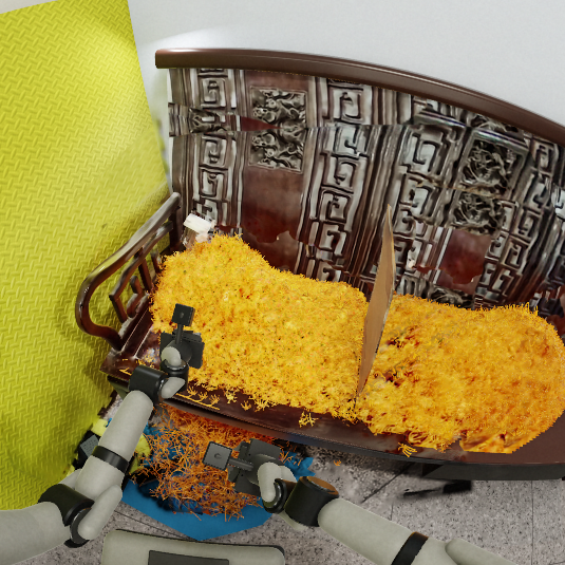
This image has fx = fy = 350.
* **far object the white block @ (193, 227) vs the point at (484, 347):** white block @ (193, 227)
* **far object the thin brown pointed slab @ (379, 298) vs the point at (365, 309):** point at (365, 309)
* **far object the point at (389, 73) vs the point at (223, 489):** point at (223, 489)
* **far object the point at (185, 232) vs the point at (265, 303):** point at (185, 232)
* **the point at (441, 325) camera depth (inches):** 37.0
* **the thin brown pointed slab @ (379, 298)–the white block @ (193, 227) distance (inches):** 23.0
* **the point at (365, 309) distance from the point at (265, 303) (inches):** 14.0
